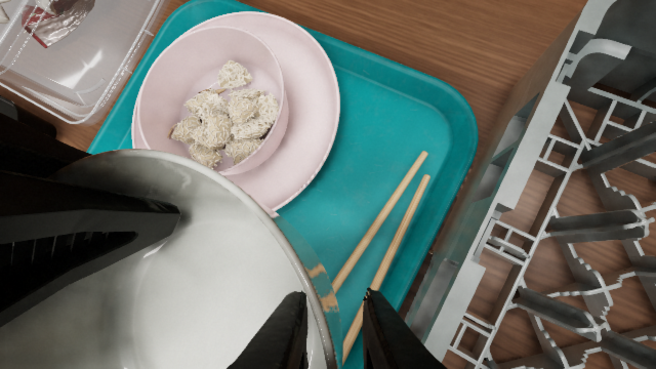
In the tool frame, the up-or-down offset from the tool line to the grey dishwasher rack at 628,47 is 7 cm up.
Lining my fingers up with the wooden chopstick at 409,215 takes a sideways move of 5 cm right.
The fingertips would come level with the wooden chopstick at 409,215 after a forward move of 16 cm.
The left/right gap between the gripper fingers and the grey dishwasher rack at 628,47 measures 17 cm right.
The forward offset of the grey dishwasher rack at 628,47 from the gripper's fingertips along the tool axis is 15 cm.
